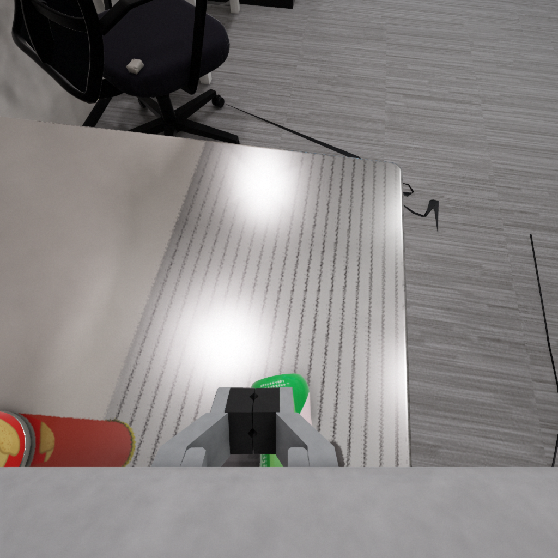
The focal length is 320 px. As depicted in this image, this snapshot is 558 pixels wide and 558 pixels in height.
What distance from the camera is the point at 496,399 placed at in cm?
103.5

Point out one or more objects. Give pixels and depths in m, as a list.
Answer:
- chair (56,38): 0.947 m

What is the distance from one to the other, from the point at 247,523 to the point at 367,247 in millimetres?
308

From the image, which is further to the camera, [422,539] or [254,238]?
[254,238]

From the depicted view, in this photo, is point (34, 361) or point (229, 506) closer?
point (229, 506)

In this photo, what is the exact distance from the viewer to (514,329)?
3.738ft

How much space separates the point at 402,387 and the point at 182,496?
251mm

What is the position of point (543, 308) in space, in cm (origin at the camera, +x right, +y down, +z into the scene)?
(96.9, 10.9, 117.2)

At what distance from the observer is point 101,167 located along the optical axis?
38.8 centimetres

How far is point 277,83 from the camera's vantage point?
1.737 m

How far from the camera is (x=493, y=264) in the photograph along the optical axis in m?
1.258

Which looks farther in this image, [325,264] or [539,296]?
[539,296]

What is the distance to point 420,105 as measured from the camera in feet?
5.490

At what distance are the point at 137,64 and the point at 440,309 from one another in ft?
4.327

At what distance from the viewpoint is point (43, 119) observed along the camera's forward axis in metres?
1.287

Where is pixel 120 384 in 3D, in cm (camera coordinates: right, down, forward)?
(-13.8, 9.2, 27.8)

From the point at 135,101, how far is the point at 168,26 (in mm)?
623

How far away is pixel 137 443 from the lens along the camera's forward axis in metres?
0.258
